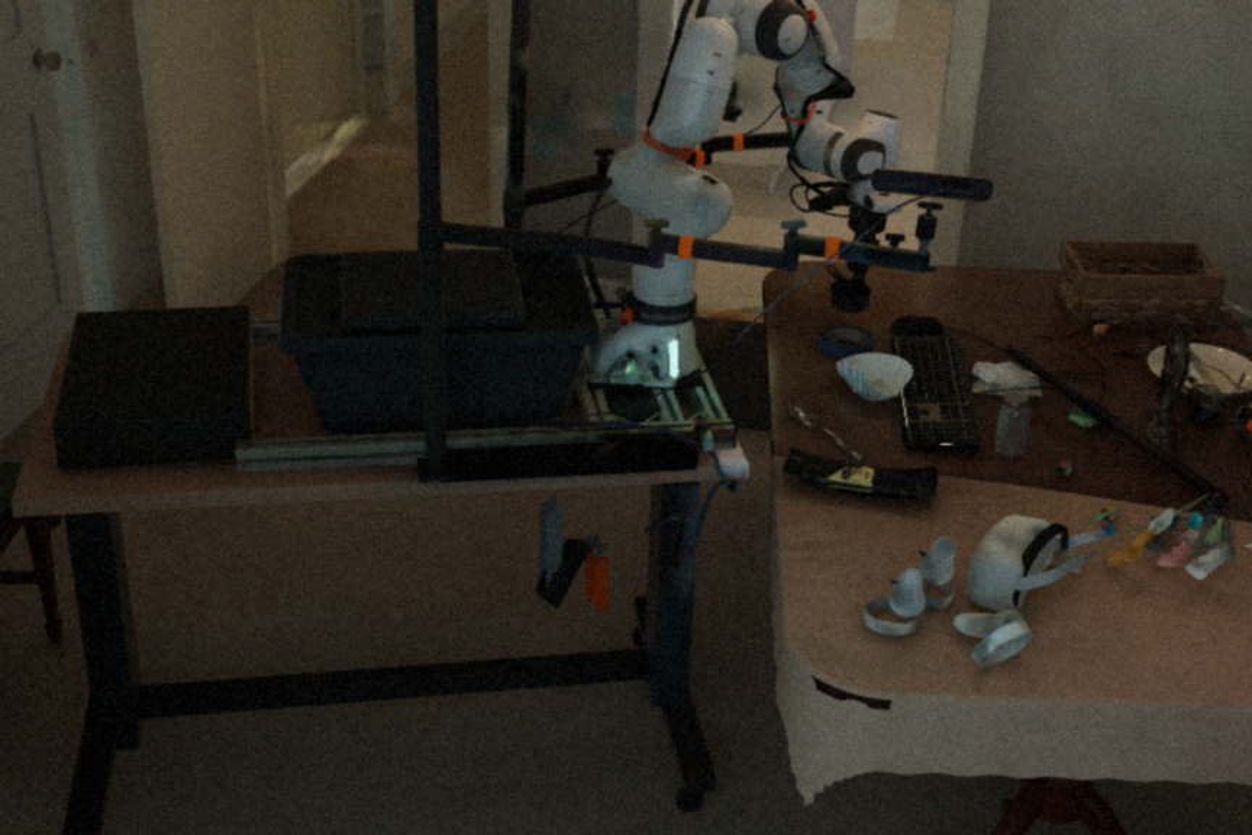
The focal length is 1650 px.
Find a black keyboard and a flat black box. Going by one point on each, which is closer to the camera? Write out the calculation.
Black keyboard: pixel (925, 402), depth ≈ 308.3 cm
Flat black box: pixel (171, 415), depth ≈ 264.9 cm
Compare the depths: 264.9 < 308.3
Closer to the camera: flat black box
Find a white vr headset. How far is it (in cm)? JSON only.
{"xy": [993, 568], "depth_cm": 248.1}
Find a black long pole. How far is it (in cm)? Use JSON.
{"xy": [1141, 441], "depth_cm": 295.5}
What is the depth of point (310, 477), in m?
2.68
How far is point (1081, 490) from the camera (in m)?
2.86
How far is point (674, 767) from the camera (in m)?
3.32
